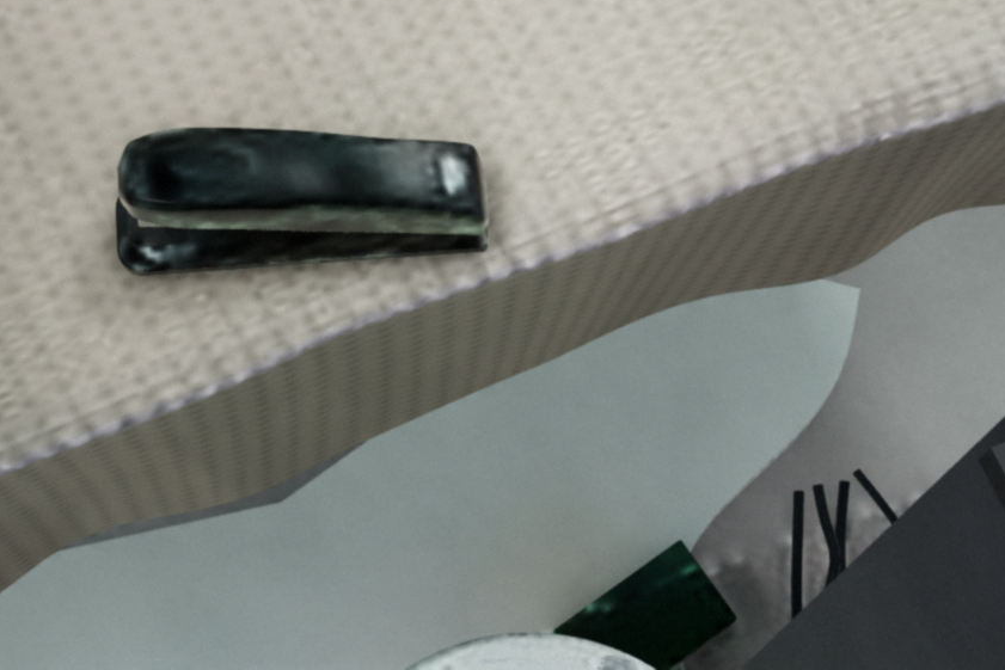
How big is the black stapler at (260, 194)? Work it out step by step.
Real size ≈ 11.8 cm
Opposite edges: (116, 205), (484, 179)
Apparent size = √((484 - 116)² + (205 - 179)²) = 369 px
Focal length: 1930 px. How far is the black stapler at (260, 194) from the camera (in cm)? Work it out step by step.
Depth = focal length · real size / apparent size = 1930 · 11.8 / 369 = 61.7 cm
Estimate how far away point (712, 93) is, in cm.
66.1
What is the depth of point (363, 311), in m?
0.63
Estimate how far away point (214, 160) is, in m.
0.59
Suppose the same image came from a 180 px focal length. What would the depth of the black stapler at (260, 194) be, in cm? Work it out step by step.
Depth = focal length · real size / apparent size = 180 · 11.8 / 369 = 5.8 cm
